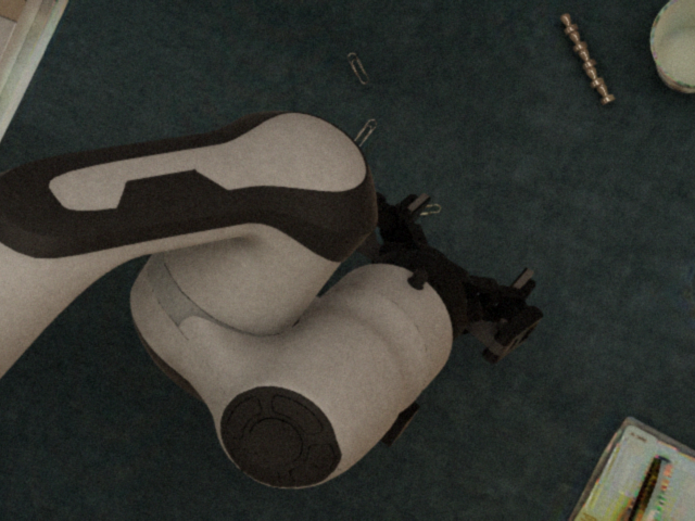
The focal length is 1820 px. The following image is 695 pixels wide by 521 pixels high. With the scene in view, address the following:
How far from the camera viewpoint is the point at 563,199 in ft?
4.921

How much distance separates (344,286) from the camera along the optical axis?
3.744 ft

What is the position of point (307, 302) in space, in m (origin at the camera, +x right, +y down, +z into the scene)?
(-0.024, 0.025, 1.078)

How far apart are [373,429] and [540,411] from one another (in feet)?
1.477

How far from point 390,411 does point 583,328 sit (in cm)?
44.5

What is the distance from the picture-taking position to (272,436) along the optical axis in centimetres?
103.6

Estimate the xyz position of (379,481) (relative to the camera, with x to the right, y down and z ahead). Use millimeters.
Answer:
(26, 181, 1490)

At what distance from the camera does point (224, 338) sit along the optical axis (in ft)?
3.470

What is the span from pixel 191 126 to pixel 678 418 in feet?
1.538

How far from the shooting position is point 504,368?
1.491 m

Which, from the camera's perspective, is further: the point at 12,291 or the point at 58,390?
the point at 58,390

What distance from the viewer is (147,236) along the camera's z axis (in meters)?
0.954

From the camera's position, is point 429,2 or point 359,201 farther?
point 429,2

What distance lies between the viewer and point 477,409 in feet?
4.887

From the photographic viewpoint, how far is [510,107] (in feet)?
4.953

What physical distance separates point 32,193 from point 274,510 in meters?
0.624

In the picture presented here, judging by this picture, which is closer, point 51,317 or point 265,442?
point 51,317
